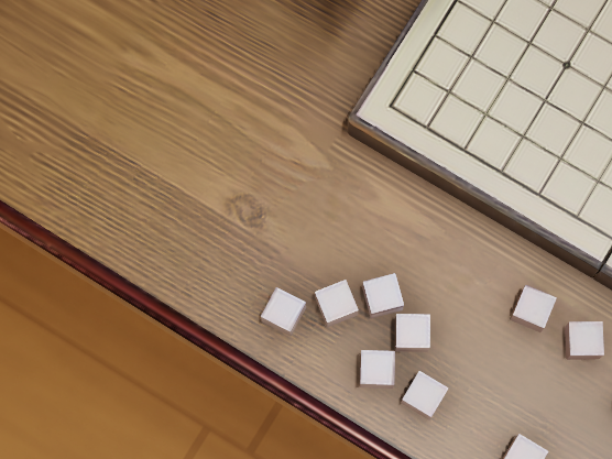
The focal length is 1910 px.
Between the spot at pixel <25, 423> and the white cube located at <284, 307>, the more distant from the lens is the spot at pixel <25, 423>.
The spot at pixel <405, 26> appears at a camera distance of 618 millimeters.
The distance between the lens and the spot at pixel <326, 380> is 612 millimeters.
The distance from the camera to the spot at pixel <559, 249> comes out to 606 millimeters.
